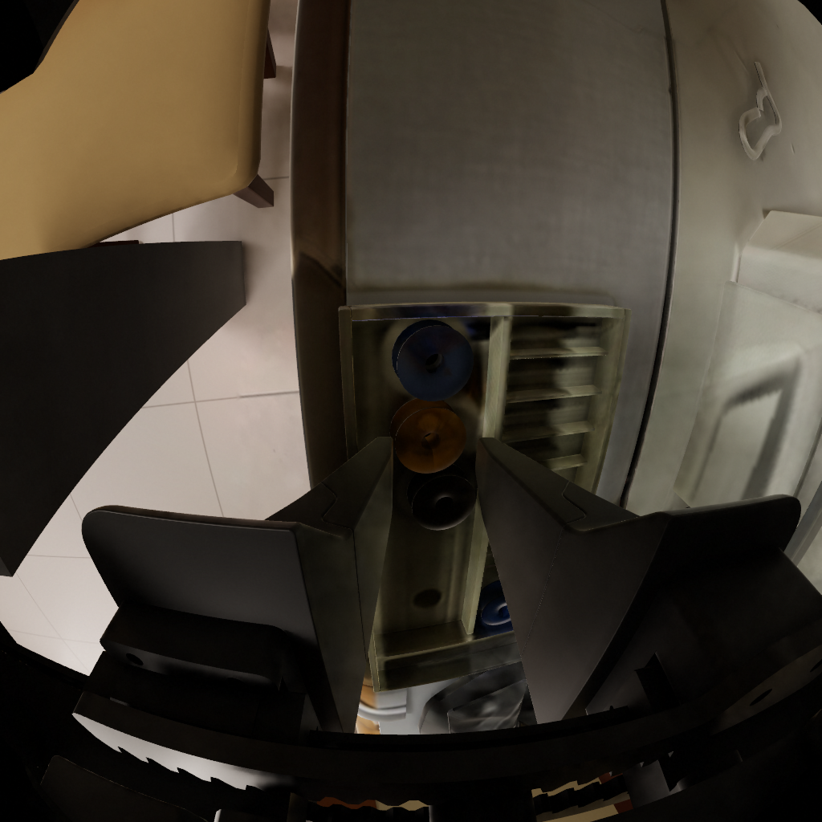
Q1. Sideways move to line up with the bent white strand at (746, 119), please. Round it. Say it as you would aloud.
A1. right by five inches

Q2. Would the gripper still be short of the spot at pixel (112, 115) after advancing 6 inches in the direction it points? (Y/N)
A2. Y

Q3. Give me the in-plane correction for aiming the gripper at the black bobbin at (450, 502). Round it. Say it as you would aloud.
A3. right by zero inches; down by one inch

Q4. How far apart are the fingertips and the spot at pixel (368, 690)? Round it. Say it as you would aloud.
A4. six inches

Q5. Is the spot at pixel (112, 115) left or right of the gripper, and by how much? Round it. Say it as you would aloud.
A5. left by eleven inches

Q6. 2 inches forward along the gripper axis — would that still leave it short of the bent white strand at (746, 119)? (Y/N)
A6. N

